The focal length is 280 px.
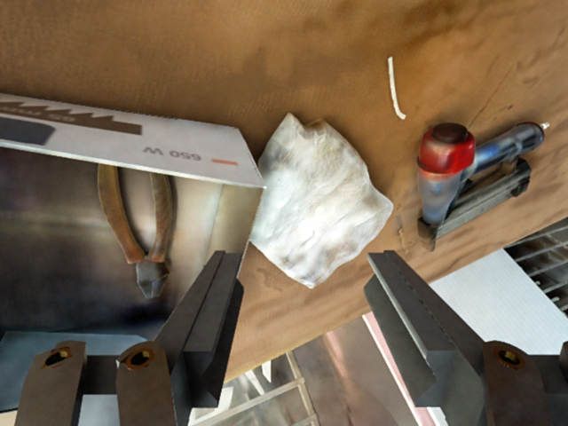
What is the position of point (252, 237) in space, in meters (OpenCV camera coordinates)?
(-0.037, 0.029, 0.327)

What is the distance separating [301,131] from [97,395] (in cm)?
23.8

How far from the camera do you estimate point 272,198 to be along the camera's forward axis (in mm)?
295

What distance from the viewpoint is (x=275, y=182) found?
0.927ft

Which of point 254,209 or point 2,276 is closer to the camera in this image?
point 254,209

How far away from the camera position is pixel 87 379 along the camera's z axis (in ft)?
0.209

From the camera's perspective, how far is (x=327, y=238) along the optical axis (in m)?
0.346

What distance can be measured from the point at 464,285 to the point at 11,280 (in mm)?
1390

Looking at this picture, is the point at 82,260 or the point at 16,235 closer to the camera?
the point at 16,235

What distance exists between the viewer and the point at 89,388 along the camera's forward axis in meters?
0.062

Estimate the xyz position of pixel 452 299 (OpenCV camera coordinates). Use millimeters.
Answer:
(676, 348, 1112)

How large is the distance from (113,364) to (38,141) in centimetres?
12.7

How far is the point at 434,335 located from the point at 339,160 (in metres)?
0.226

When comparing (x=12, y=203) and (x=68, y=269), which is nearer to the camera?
(x=12, y=203)

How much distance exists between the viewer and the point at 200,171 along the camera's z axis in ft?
0.549

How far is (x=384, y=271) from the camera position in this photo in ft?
0.361

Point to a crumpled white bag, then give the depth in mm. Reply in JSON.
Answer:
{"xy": [315, 195], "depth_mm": 308}

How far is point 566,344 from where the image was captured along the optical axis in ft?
0.221
